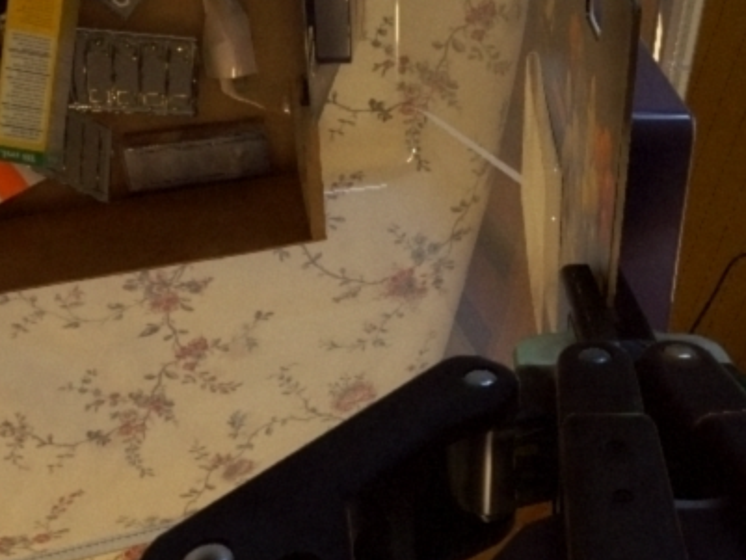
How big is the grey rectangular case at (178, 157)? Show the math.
Real span ≈ 9.3 cm
Edges: (122, 165), (267, 147)
Apparent span = sqrt((267 - 122)^2 + (165 - 147)^2) = 146 px
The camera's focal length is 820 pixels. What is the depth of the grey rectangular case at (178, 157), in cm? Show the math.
Distance = focal length * real span / apparent span = 820 * 9.3 / 146 = 52.2 cm
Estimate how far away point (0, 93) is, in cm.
43.3
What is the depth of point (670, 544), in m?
0.083
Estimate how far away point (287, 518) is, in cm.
9.2
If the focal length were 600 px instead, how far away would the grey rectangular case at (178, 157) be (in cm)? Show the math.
Distance = focal length * real span / apparent span = 600 * 9.3 / 146 = 38.2 cm
